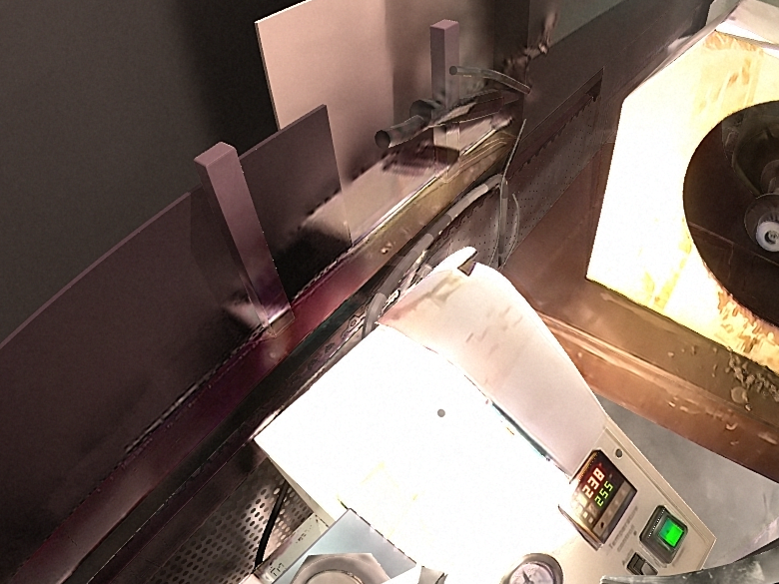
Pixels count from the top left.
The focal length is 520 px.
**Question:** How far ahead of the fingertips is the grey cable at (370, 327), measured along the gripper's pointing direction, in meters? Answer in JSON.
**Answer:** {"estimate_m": 0.249}

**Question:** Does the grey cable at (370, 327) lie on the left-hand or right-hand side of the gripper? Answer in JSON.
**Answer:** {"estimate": "left"}

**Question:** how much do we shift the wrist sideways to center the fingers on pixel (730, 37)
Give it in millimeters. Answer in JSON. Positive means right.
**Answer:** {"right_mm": 224}

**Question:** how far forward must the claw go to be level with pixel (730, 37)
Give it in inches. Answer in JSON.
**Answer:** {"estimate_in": 12.8}

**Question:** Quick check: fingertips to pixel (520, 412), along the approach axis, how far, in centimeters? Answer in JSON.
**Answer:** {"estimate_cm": 22.3}

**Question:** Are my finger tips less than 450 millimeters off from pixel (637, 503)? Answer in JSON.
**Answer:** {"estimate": true}

